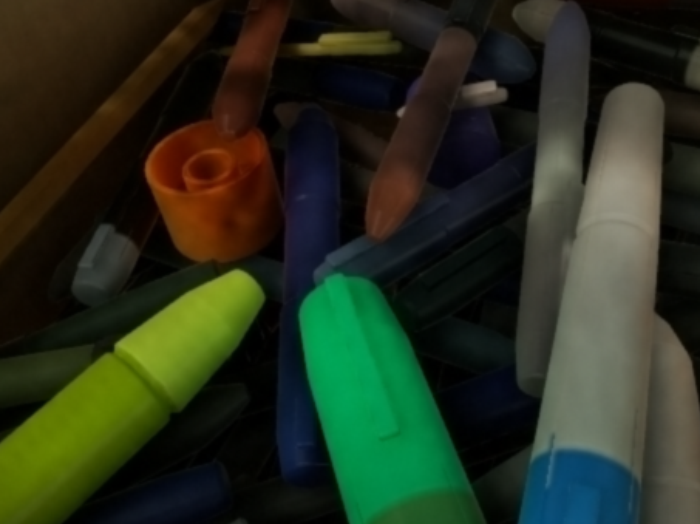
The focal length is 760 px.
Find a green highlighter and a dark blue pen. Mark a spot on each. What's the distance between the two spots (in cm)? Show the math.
Green highlighter: at (350, 340), depth ≈ 11.1 cm
Dark blue pen: at (506, 183), depth ≈ 14.5 cm
Gap across the image ≈ 3.7 cm
Depth gap = 14.5 - 11.1 = 3.4 cm
Straight-line distance = sqrt(gap across the image^2 + depth gap^2) = sqrt(3.7^2 + 3.4^2) = 5.0 cm
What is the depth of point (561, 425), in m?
0.09
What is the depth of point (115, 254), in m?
0.15
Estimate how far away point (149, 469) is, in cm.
12.4
